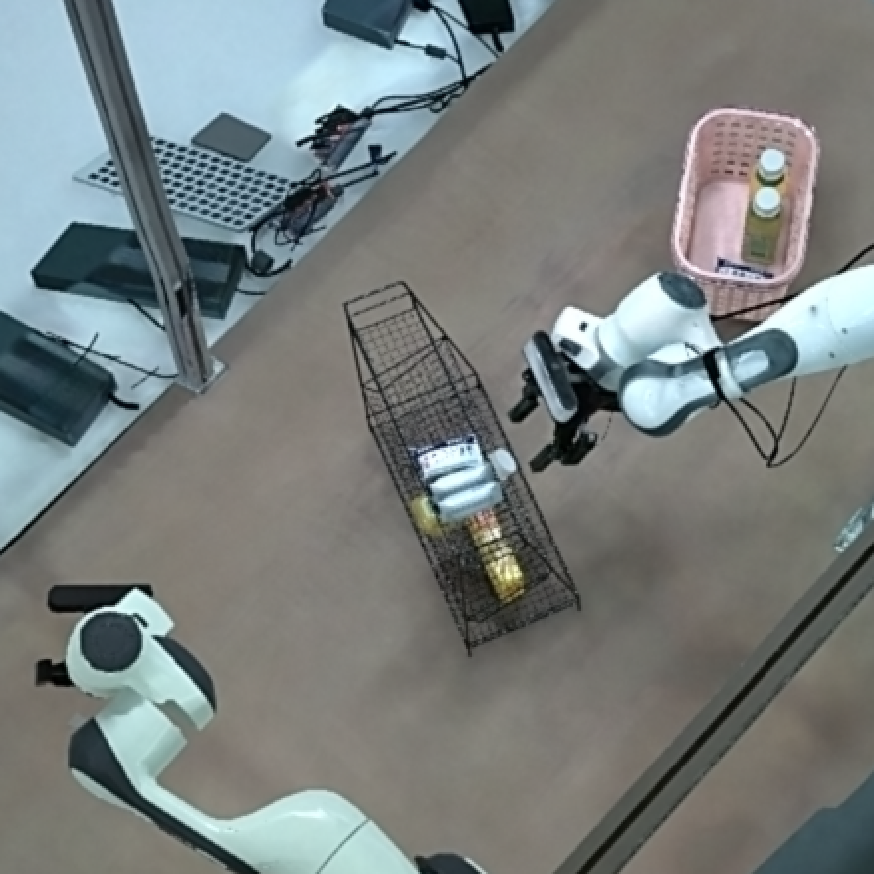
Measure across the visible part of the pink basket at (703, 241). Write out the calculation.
Actual size ≈ 19.2 cm
Edges: (679, 202), (807, 222)
Size in the image = √((807 - 679)² + (222 - 202)²) = 130 px
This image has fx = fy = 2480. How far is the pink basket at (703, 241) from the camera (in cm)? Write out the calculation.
Distance from the camera = focal length · actual size / size in the image = 2480 · 19.2 / 130 = 366.3 cm
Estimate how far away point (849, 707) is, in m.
3.60
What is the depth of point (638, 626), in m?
3.65
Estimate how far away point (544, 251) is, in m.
3.85
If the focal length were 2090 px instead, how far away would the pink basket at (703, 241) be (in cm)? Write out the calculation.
Distance from the camera = focal length · actual size / size in the image = 2090 · 19.2 / 130 = 308.7 cm
